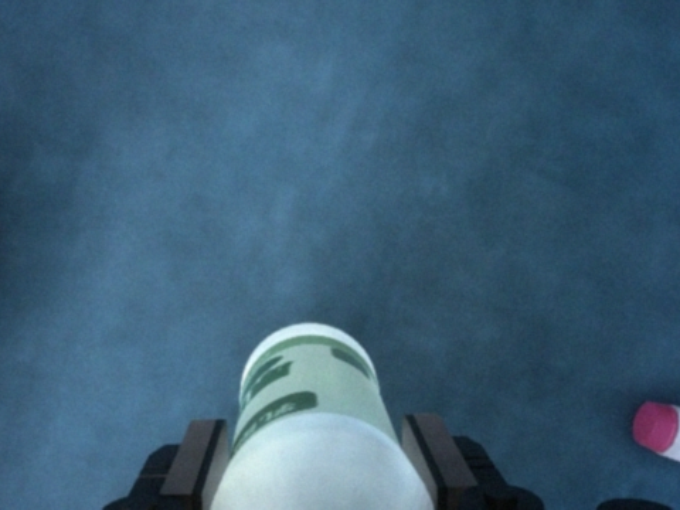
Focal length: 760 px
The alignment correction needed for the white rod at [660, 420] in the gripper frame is 10.5 cm to the right and 1.7 cm down.
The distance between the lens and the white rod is 22.9 cm.
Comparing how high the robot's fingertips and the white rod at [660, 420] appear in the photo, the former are lower.
